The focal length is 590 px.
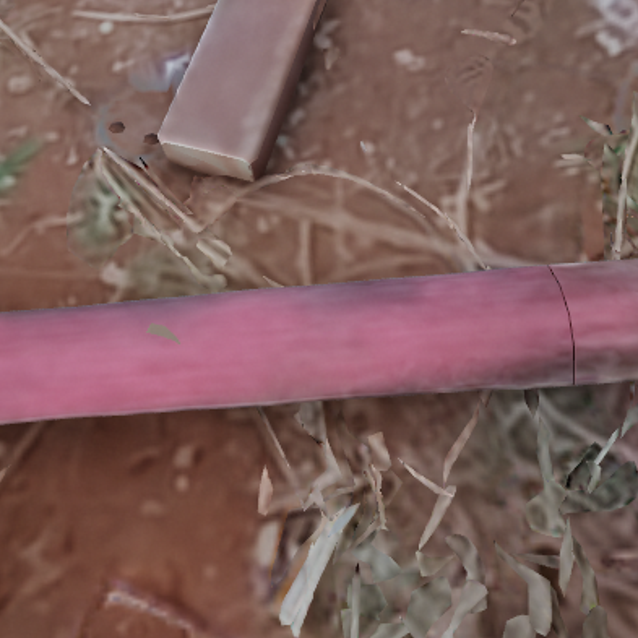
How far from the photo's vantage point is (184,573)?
216mm

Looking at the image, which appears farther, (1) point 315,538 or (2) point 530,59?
(2) point 530,59

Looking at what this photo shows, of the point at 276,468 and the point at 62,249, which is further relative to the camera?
the point at 62,249

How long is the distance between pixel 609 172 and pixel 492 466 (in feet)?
0.425

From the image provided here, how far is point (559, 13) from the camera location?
290 millimetres

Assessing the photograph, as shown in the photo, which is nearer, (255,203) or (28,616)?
(28,616)

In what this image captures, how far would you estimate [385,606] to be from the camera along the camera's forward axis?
19.7 centimetres

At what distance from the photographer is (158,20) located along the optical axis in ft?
0.959

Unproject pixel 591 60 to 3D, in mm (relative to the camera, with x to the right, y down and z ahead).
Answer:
(120, -115, 285)

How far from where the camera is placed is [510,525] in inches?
8.49

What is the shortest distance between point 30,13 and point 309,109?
154mm

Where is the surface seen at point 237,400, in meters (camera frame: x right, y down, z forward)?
(-0.027, 0.027, 0.191)

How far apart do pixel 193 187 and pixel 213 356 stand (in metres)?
0.100

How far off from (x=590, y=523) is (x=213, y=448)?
137 millimetres

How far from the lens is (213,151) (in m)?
0.245

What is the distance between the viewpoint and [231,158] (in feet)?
0.806

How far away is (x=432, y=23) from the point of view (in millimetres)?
291
